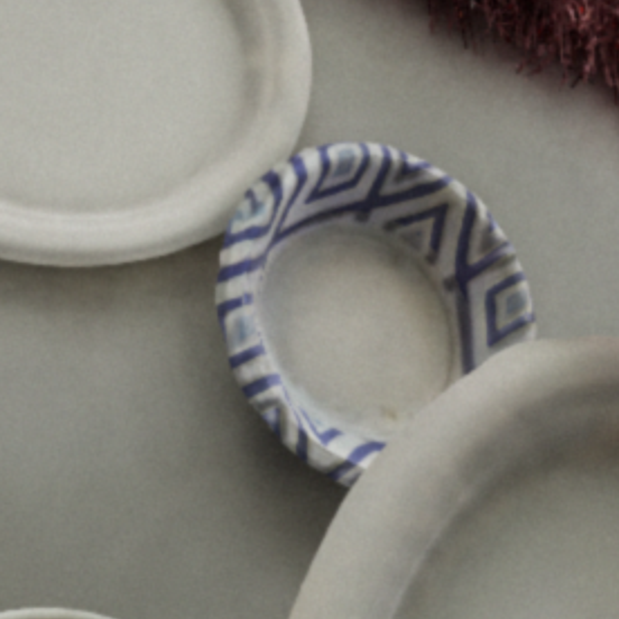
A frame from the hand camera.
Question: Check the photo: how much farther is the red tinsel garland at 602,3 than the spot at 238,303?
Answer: 13.4 centimeters

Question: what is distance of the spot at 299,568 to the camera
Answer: 28.7 centimeters

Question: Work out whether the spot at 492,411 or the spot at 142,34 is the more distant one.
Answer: the spot at 142,34

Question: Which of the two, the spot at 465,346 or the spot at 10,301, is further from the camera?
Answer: the spot at 465,346

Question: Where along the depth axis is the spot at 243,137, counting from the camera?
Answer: 32.9 centimeters

